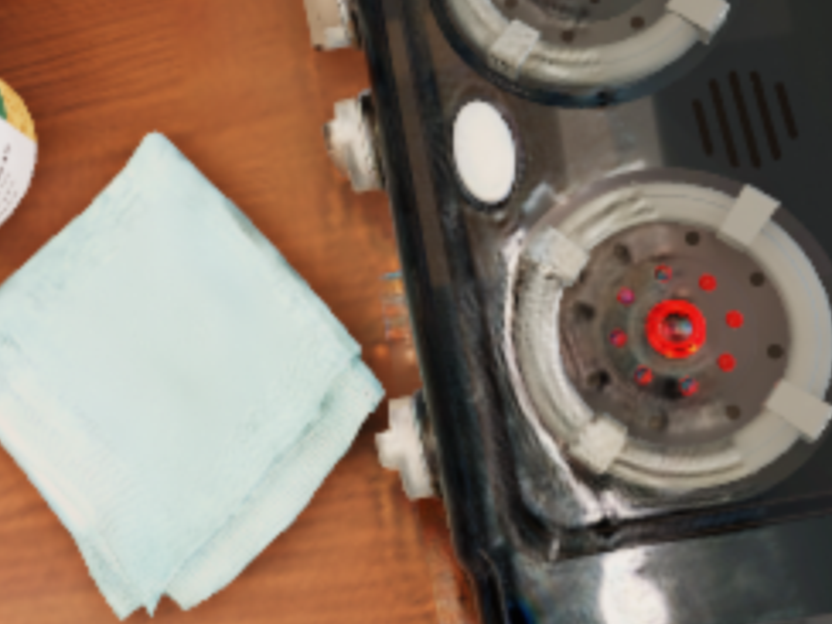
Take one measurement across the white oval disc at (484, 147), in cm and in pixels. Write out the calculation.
Physical size ≈ 2.9 cm
Edge pixels: (484, 102), (484, 201)
Apparent size = 201 - 102 = 99 px
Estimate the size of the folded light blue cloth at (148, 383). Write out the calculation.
Physical size ≈ 12.2 cm
Edge pixels: (27, 262), (289, 524)
Apparent size = √((289 - 27)² + (524 - 262)²) = 371 px
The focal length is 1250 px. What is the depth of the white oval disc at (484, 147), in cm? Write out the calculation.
Depth = focal length · physical size / apparent size = 1250 · 2.9 / 99 = 36.6 cm
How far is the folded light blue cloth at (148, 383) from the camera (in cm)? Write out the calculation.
Depth = focal length · physical size / apparent size = 1250 · 12.2 / 371 = 41.1 cm
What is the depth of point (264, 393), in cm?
38.2
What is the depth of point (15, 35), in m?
0.444
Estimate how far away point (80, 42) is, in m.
0.438
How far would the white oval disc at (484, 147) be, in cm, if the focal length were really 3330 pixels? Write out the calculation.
Depth = focal length · physical size / apparent size = 3330 · 2.9 / 99 = 97.5 cm
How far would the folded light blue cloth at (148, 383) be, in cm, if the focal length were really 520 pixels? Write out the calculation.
Depth = focal length · physical size / apparent size = 520 · 12.2 / 371 = 17.1 cm
